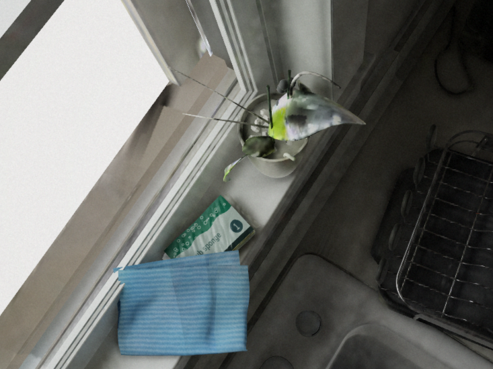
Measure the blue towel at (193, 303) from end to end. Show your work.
Physical size ≈ 17.4 cm
Edges: (117, 309), (248, 300)
Apparent size = √((248 - 117)² + (309 - 300)²) = 131 px
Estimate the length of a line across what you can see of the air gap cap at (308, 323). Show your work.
Physical size ≈ 4.4 cm
Edges: (299, 333), (318, 314)
Apparent size = √((318 - 299)² + (333 - 314)²) = 27 px
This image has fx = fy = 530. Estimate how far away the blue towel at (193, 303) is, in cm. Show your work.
Distance from the camera = focal length × physical size / apparent size = 530 × 17.4 / 131 = 70.4 cm
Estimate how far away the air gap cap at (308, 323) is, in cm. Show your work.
Distance from the camera = focal length × physical size / apparent size = 530 × 4.4 / 27 = 86.4 cm
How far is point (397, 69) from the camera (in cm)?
103.2
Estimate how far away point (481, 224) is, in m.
0.912
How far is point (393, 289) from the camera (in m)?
0.907
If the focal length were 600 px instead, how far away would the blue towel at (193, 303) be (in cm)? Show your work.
Distance from the camera = focal length × physical size / apparent size = 600 × 17.4 / 131 = 79.7 cm
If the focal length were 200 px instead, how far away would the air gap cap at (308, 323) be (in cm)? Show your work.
Distance from the camera = focal length × physical size / apparent size = 200 × 4.4 / 27 = 32.6 cm
